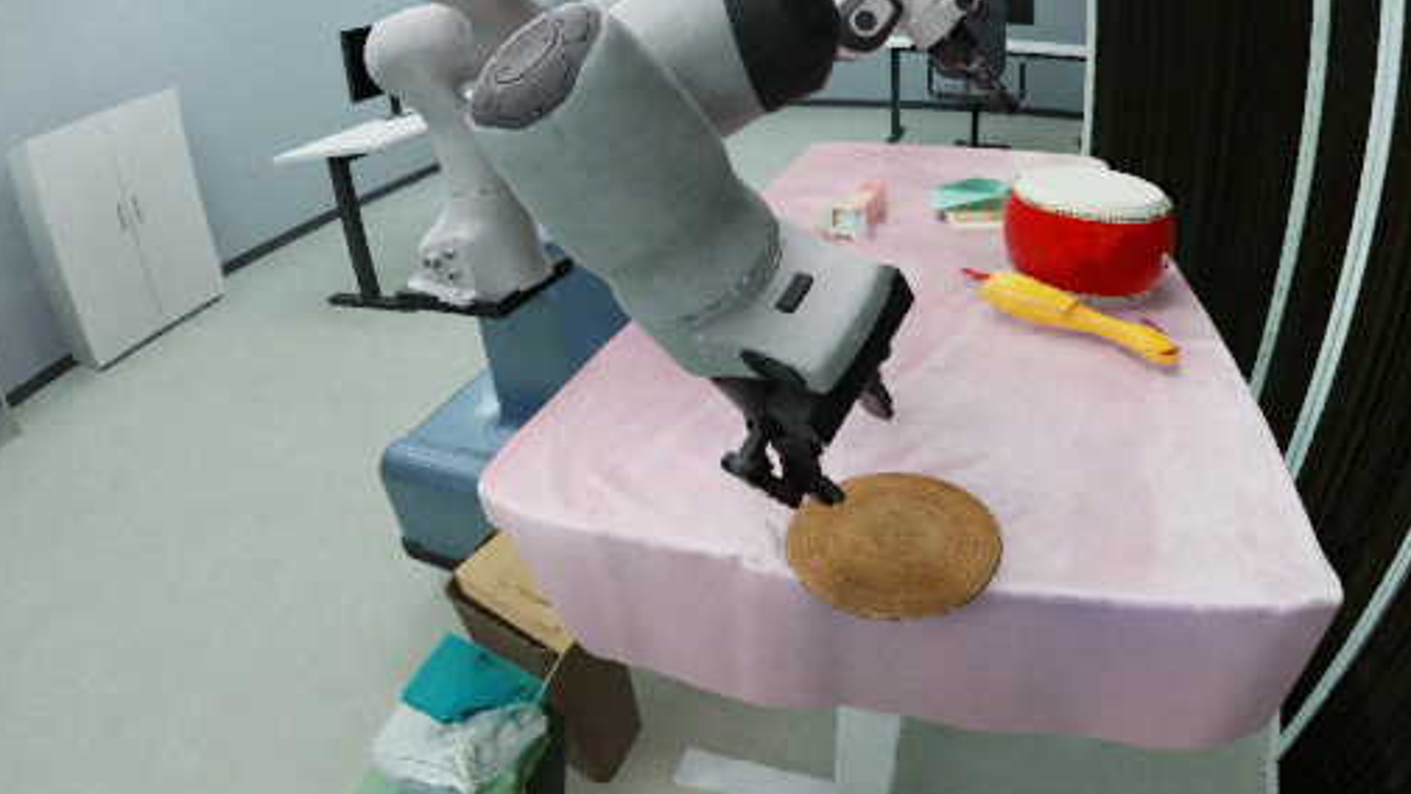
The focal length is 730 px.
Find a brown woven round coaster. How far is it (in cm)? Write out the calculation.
Pixel: (912, 552)
Edges: (785, 546), (1003, 546)
Size in the image = 1003 − 785 = 218 px
Real size ≈ 15.5 cm
Depth = focal length × real size / size in the image = 730 × 15.5 / 218 = 51.9 cm
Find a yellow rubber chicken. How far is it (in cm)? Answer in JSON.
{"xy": [1007, 294], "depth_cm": 78.0}
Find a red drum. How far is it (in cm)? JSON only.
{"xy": [1049, 230], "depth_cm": 79.6}
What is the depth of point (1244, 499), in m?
0.49
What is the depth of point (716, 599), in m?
0.52
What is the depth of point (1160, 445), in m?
0.56
